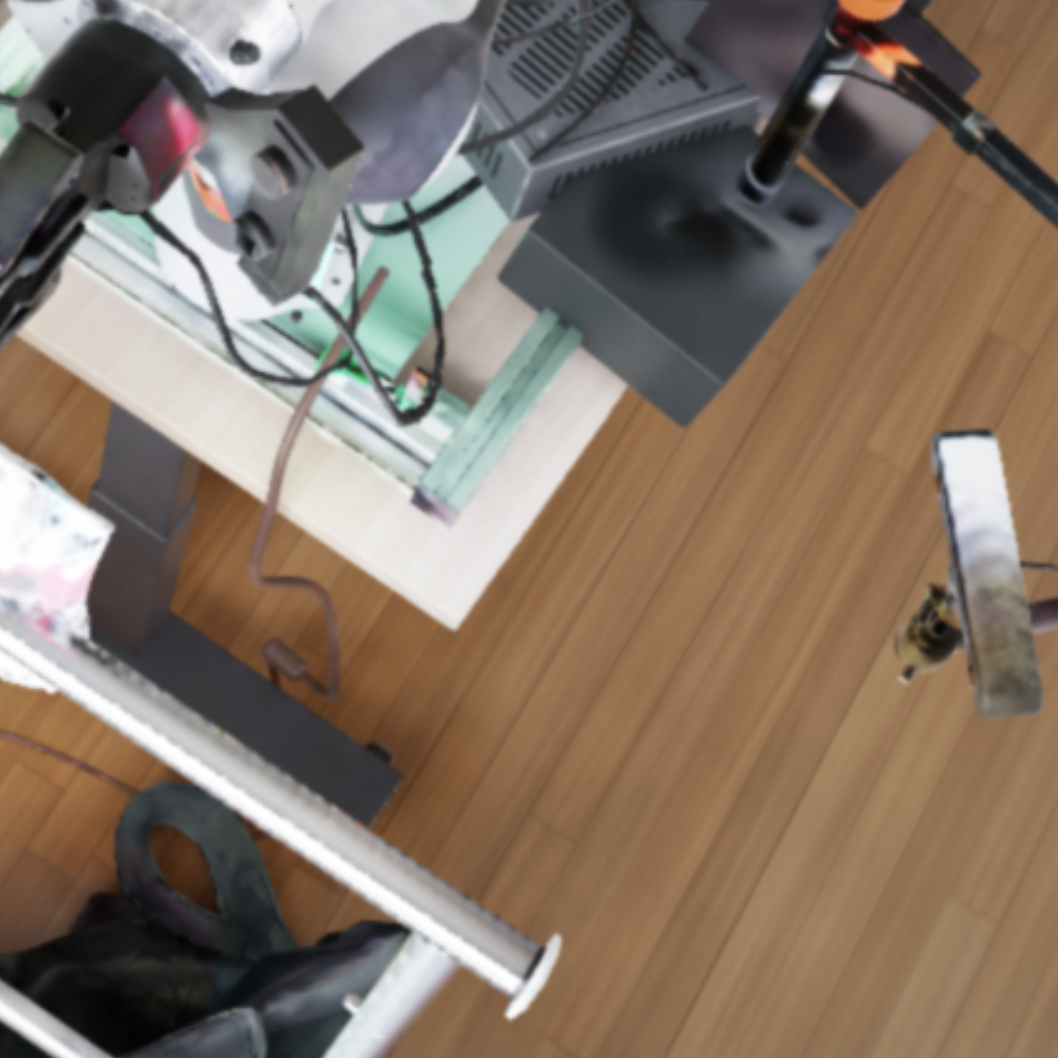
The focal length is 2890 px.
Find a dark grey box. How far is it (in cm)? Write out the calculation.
Location: (684, 228)
Edge pixels: (585, 172), (773, 322)
Size in the image = √((773 - 585)² + (322 - 172)²) = 241 px
True size ≈ 18.6 cm
Distance from the camera = focal length × true size / size in the image = 2890 × 18.6 / 241 = 223.0 cm
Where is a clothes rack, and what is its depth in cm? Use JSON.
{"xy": [255, 792], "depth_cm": 118.8}
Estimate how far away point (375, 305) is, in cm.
226.5
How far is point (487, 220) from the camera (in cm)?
231.3
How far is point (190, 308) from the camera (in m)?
2.258
